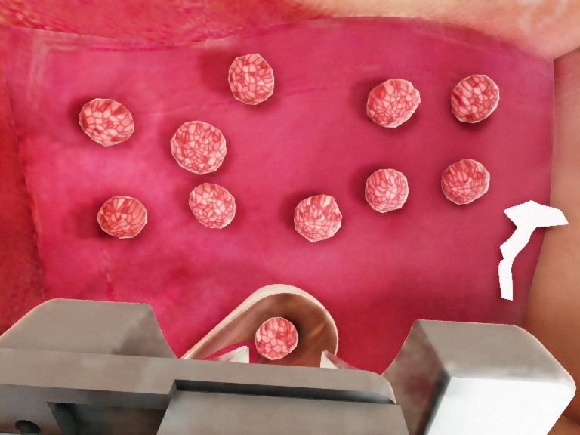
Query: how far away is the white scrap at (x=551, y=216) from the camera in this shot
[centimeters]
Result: approx. 19.8 cm
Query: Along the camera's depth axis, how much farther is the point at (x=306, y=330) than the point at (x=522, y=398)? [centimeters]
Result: approx. 17.0 cm
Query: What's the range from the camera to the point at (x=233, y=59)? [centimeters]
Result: approx. 17.3 cm
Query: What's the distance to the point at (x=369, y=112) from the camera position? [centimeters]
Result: approx. 17.3 cm
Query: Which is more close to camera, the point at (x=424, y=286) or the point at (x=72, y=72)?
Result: the point at (x=72, y=72)
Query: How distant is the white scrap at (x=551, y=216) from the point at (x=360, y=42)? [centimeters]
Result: approx. 17.4 cm
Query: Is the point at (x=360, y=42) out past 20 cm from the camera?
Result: no
